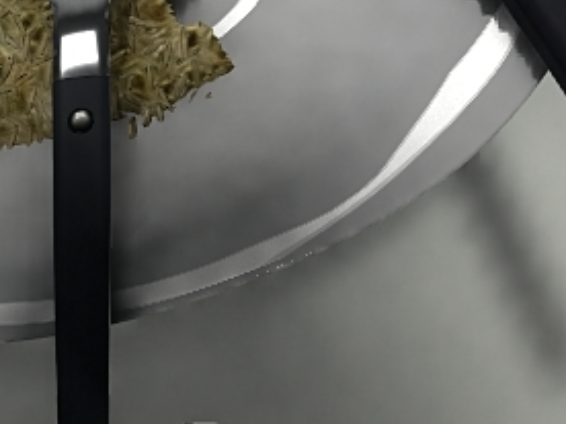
<question>Taking 30 cm as the threshold, is the spot at pixel (398, 398) beyond it from the camera?</question>
<answer>nope</answer>
<question>Give the depth of the spot at pixel (220, 398) relative to the camera.</question>
<answer>It's 17.5 cm away.</answer>
<question>How far off is the spot at pixel (46, 187) from whoever took this picture?</question>
<answer>The spot at pixel (46, 187) sits about 13.0 cm away.</answer>
